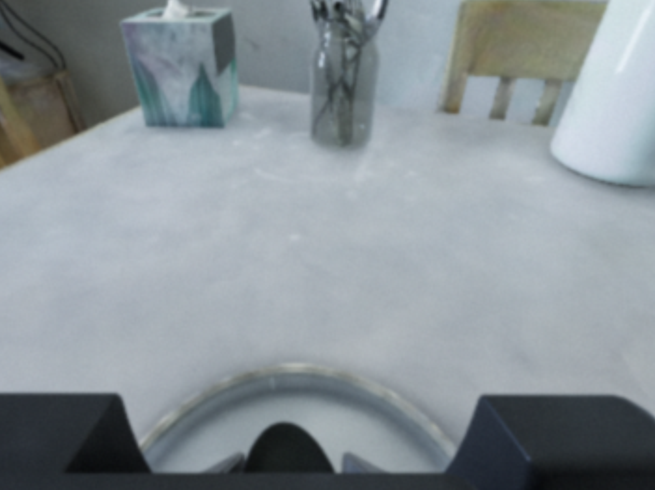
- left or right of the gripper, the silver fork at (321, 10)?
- For the silver fork at (321, 10), it's right.
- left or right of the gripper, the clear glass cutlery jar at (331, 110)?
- For the clear glass cutlery jar at (331, 110), it's right.
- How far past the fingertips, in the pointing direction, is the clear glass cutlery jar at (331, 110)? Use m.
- 0.334 meters from the fingertips.
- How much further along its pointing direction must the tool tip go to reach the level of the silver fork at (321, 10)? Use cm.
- 35.0 centimeters more.
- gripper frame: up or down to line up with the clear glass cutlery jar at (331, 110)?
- In the gripper's frame, the vertical direction toward the clear glass cutlery jar at (331, 110) is up.
